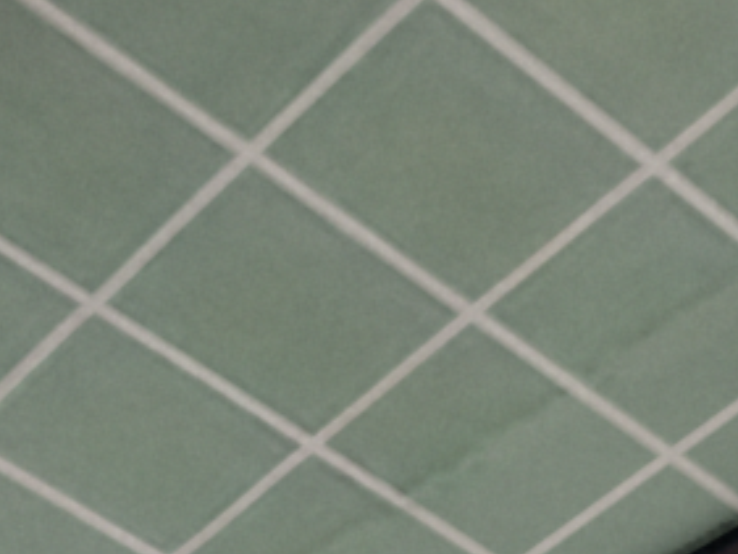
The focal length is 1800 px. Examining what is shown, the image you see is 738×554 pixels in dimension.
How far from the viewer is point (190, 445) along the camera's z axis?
30.4cm

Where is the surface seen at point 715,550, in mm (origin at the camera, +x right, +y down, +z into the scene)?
(60, 47, 316)

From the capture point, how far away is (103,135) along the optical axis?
0.265 m

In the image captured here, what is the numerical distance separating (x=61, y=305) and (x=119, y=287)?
0.40 inches

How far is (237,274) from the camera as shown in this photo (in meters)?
0.282

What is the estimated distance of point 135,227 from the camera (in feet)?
0.905

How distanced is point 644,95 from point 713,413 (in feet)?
0.212

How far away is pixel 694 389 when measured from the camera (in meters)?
0.298

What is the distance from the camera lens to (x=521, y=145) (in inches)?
10.54

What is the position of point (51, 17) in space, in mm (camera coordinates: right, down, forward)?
(-45, -37, 252)

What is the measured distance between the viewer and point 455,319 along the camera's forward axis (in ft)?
0.946

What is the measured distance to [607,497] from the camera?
0.313m

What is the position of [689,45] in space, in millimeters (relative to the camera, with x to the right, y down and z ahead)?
(46, -33, 258)

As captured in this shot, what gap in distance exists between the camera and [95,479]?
1.013 feet
